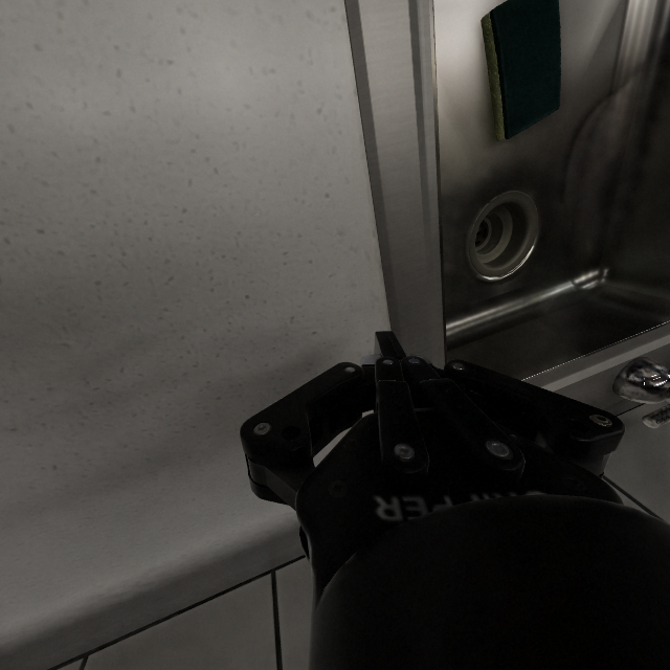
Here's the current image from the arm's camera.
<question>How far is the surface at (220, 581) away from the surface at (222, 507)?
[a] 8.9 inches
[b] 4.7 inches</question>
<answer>[b]</answer>
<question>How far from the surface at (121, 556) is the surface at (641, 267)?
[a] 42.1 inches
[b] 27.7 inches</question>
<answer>[b]</answer>
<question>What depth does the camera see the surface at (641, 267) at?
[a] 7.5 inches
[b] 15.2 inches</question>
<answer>[b]</answer>
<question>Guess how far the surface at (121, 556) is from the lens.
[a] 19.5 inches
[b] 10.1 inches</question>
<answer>[b]</answer>
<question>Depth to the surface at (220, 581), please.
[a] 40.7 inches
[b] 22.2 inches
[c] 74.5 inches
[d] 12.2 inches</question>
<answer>[d]</answer>
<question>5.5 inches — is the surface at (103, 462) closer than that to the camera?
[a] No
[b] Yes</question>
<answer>[a]</answer>
